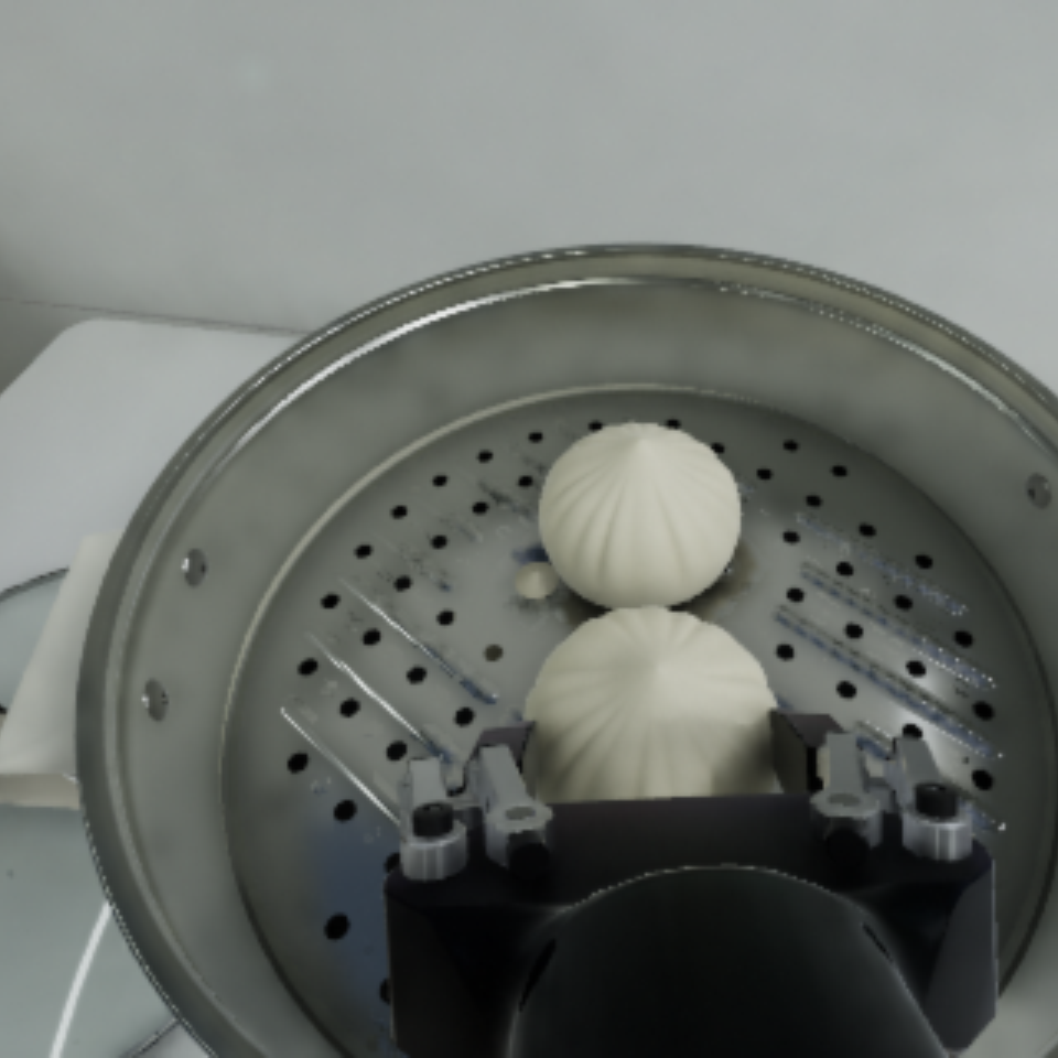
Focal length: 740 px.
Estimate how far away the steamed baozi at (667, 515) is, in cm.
27.0
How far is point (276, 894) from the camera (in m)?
0.219
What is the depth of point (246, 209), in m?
0.522
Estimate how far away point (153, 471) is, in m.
0.510
